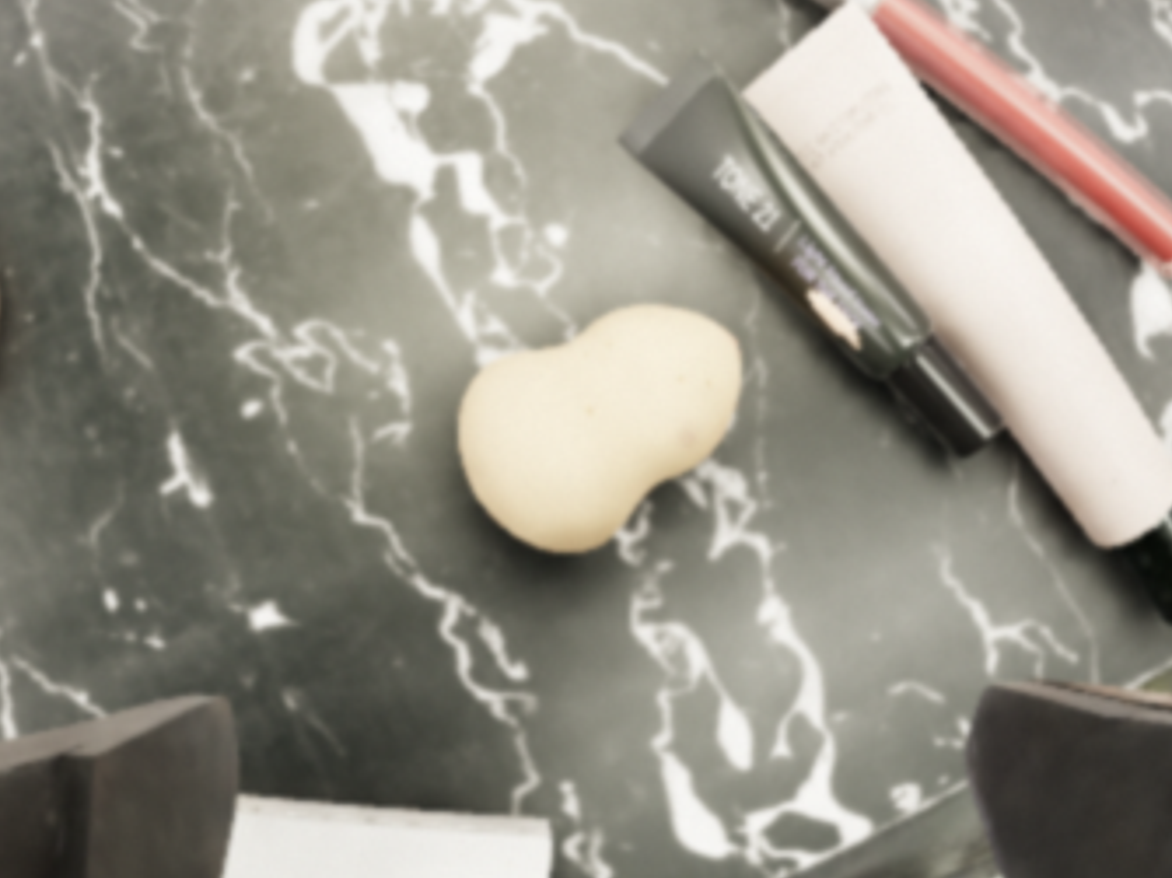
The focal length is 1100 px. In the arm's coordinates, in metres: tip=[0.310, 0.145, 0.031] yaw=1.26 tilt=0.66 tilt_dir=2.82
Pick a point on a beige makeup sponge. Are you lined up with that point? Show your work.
Beige makeup sponge: at (606, 407)
Where the gripper would land, going straight down: (574, 581)
Error right in the image ≈ 0.003 m
Error up in the image ≈ 0.033 m
Image right, in the arm's axes = (cos(yaw), sin(yaw)) = (cos(1.26), sin(1.26)) = (0.306, 0.952)
Image up, in the arm's axes = (-sin(yaw), cos(yaw)) = (-0.952, 0.306)
Move = error right × image right + error up × image up = 0.003 × (0.306, 0.952) + 0.033 × (-0.952, 0.306) = (-0.030, 0.013) m
Goal = tip + move = (0.310, 0.145) + (-0.030, 0.013) = (0.280, 0.158) m
Distance to move = √((-0.030)² + 0.013²) = 0.033 m
Lined up (within 0.02 m)? 0.033 ≥ 0.02, so no
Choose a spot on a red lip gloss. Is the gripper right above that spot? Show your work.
Red lip gloss: at (963, 75)
Where the gripper would land, going straight down: (574, 581)
Error right in the image ≈ 0.084 m
Error up in the image ≈ 0.107 m
Image right, in the arm's axes = (cos(yaw), sin(yaw)) = (cos(1.26), sin(1.26)) = (0.306, 0.952)
Image up, in the arm's axes = (-sin(yaw), cos(yaw)) = (-0.952, 0.306)
Move = error right × image right + error up × image up = 0.084 × (0.306, 0.952) + 0.107 × (-0.952, 0.306) = (-0.076, 0.113) m
Goal = tip + move = (0.310, 0.145) + (-0.076, 0.113) = (0.234, 0.258) m
Distance to move = √((-0.076)² + 0.113²) = 0.136 m
Lined up (within 0.02 m)? 0.136 ≥ 0.02, so no
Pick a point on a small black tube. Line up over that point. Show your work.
Small black tube: at (809, 243)
Where the gripper would land, going straight down: (574, 581)
Error right in the image ≈ 0.046 m
Error up in the image ≈ 0.067 m
Image right, in the arm's axes = (cos(yaw), sin(yaw)) = (cos(1.26), sin(1.26)) = (0.306, 0.952)
Image up, in the arm's axes = (-sin(yaw), cos(yaw)) = (-0.952, 0.306)
Move = error right × image right + error up × image up = 0.046 × (0.306, 0.952) + 0.067 × (-0.952, 0.306) = (-0.050, 0.064) m
Goal = tip + move = (0.310, 0.145) + (-0.050, 0.064) = (0.260, 0.209) m
Distance to move = √((-0.050)² + 0.064²) = 0.081 m
Lined up before moving (within 0.02 m)? 0.081 ≥ 0.02, so no
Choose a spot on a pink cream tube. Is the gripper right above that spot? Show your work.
Pink cream tube: at (865, 148)
Where the gripper would land, going straight down: (574, 581)
Error right in the image ≈ 0.060 m
Error up in the image ≈ 0.089 m
Image right, in the arm's axes = (cos(yaw), sin(yaw)) = (cos(1.26), sin(1.26)) = (0.306, 0.952)
Image up, in the arm's axes = (-sin(yaw), cos(yaw)) = (-0.952, 0.306)
Move = error right × image right + error up × image up = 0.060 × (0.306, 0.952) + 0.089 × (-0.952, 0.306) = (-0.066, 0.084) m
Goal = tip + move = (0.310, 0.145) + (-0.066, 0.084) = (0.244, 0.229) m
Distance to move = √((-0.066)² + 0.084²) = 0.107 m
Lined up (within 0.02 m)? 0.107 ≥ 0.02, so no
